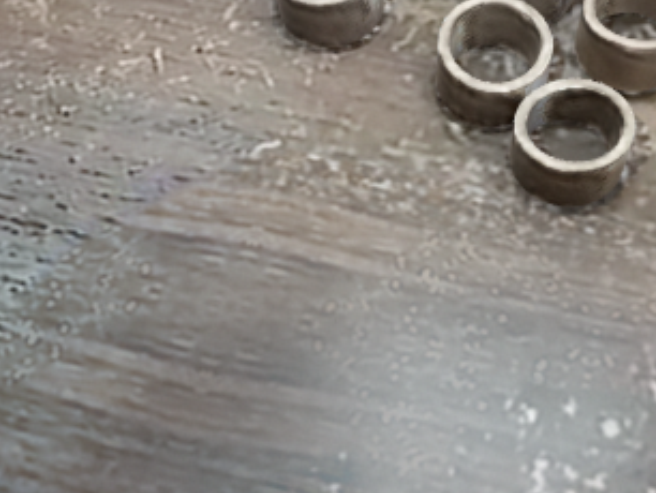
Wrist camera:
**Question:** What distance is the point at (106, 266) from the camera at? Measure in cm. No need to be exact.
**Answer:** About 19 cm.

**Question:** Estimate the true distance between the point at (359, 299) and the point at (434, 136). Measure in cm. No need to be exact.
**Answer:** About 4 cm.

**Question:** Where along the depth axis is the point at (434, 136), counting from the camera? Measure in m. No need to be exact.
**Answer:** About 0.20 m.

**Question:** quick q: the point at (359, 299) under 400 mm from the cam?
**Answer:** Yes.

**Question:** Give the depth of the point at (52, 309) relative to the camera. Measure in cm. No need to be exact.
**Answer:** About 19 cm.

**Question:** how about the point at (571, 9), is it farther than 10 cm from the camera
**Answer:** Yes.

